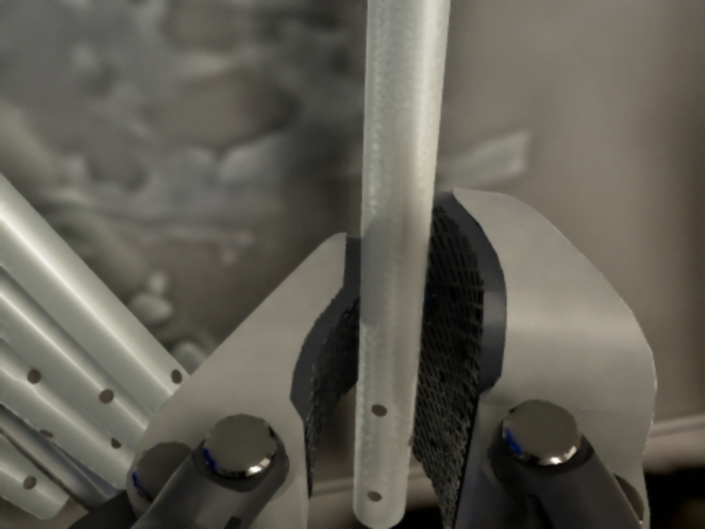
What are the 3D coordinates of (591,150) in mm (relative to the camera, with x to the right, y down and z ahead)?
(41, -20, 132)

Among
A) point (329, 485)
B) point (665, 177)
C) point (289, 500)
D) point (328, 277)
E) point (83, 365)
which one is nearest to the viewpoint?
point (289, 500)

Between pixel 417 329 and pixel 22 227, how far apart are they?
7.2 cm

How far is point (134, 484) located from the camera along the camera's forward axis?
89 mm

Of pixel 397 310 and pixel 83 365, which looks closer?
pixel 397 310

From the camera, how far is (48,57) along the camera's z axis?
0.129 meters

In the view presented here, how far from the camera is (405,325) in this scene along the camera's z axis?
0.429 ft

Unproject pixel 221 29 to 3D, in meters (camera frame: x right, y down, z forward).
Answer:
(-0.021, -0.038, 0.125)

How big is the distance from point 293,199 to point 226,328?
3.5 centimetres

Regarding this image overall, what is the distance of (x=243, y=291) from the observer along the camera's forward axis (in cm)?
15.4

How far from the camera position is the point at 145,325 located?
16.1 centimetres

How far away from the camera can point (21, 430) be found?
16.4 centimetres

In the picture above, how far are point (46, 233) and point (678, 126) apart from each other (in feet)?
0.368

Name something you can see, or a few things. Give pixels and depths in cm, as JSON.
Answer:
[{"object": "silver rod", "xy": [94, 303], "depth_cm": 14.6}]

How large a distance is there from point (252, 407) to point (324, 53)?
6.0 cm

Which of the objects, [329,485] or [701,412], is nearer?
[701,412]

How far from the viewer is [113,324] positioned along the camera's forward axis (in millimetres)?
148

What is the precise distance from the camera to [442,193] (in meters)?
0.101
